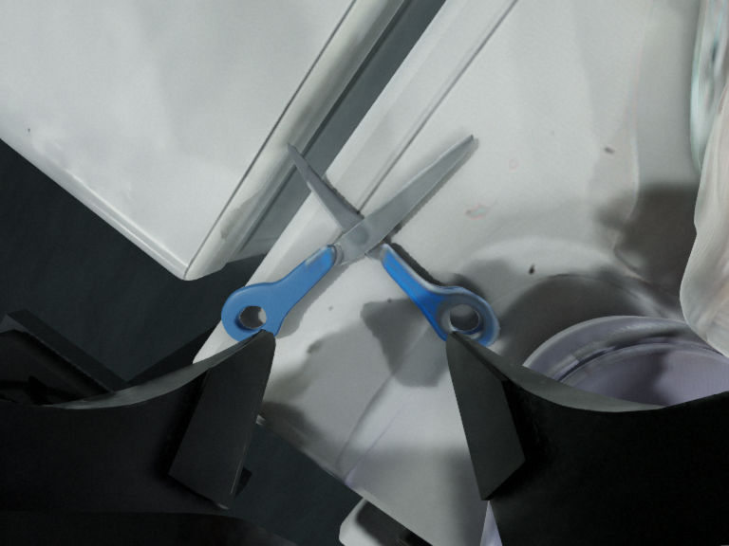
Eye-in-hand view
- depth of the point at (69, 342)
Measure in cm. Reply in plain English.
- The camera depth at the point at (69, 342) is 22.6cm.
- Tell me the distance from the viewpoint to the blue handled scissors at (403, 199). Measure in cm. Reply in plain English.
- The blue handled scissors at (403, 199) appear at a camera distance of 18.5cm.
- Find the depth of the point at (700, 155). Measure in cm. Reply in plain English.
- The point at (700, 155) sits 17.3cm from the camera.
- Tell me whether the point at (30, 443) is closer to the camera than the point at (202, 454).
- Yes
